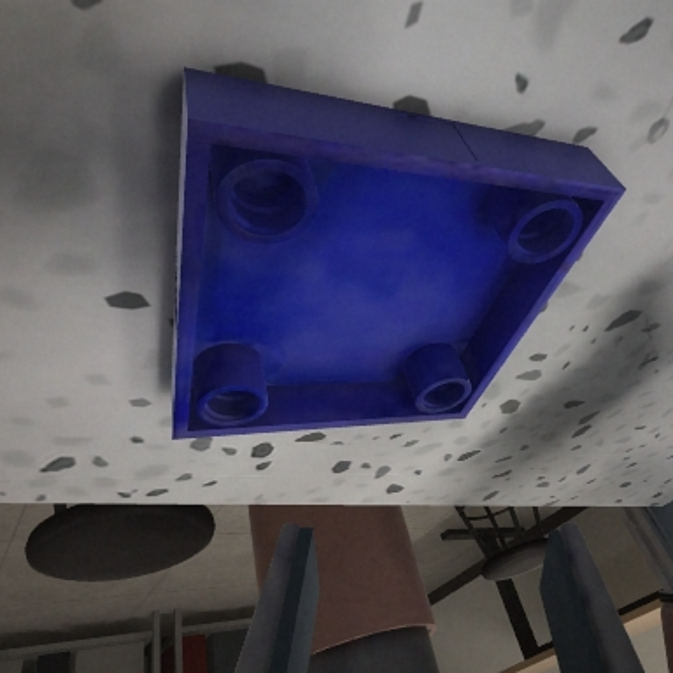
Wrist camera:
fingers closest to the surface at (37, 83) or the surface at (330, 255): The surface at (330, 255).
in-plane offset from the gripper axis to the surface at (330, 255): Left: 3.7 centimetres and up: 2.8 centimetres.
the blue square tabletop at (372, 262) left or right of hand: Left.
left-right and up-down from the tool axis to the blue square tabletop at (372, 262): Left: 2.0 centimetres and up: 2.2 centimetres.
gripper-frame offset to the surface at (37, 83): Left: 11.3 centimetres, up: 9.7 centimetres and forward: 8.6 centimetres.
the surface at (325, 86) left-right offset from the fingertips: Left: 3.2 centimetres.
